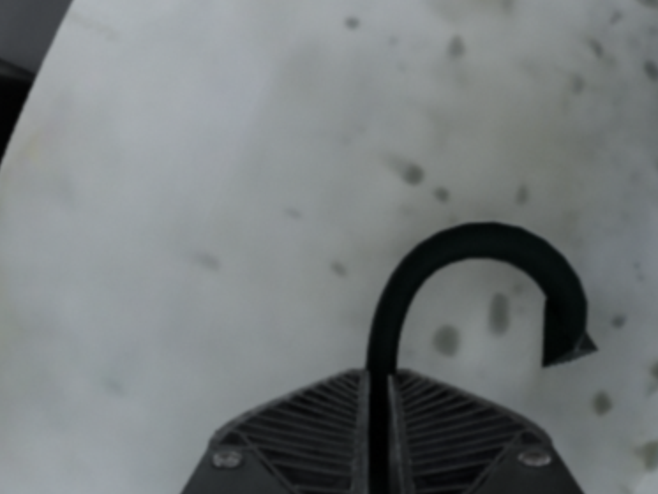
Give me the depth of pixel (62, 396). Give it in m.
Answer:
0.178 metres
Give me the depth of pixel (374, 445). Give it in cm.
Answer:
12.7 centimetres
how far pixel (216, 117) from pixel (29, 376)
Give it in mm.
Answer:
102 millimetres
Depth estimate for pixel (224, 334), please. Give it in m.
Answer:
0.171 metres
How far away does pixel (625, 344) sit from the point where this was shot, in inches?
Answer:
6.5 inches
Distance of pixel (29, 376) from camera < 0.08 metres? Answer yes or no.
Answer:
no
